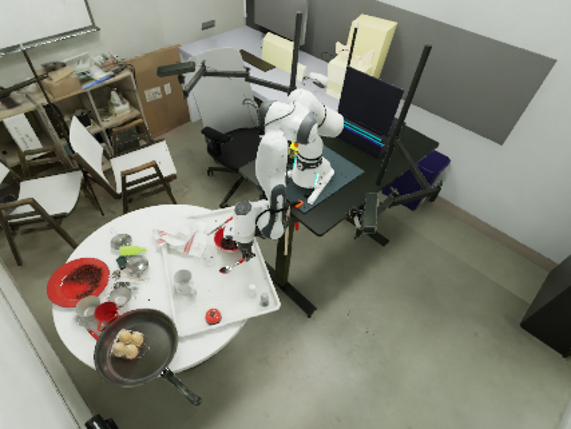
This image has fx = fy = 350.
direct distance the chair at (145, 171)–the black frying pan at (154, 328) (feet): 5.0
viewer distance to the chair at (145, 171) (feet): 8.5
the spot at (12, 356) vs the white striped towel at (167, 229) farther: white striped towel at (167, 229)
